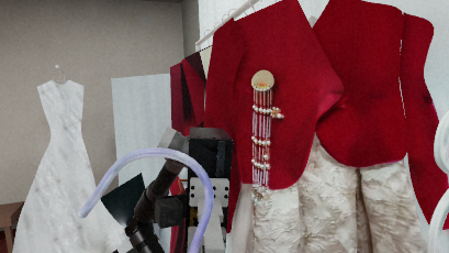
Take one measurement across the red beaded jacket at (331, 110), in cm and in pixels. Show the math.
True size ≈ 51.6 cm
Edges: (204, 116), (434, 106)
Size in pixels = √((434 − 204)² + (116 − 106)²) = 230 px
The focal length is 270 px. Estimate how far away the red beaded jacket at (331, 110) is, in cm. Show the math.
Distance from the camera = focal length × true size ÷ size in pixels = 270 × 51.6 ÷ 230 = 60.6 cm
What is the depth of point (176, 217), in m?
0.262
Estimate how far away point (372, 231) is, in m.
0.602
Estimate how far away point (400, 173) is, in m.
0.573
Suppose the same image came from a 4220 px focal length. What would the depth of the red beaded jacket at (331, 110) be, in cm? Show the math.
Distance from the camera = focal length × true size ÷ size in pixels = 4220 × 51.6 ÷ 230 = 946.7 cm
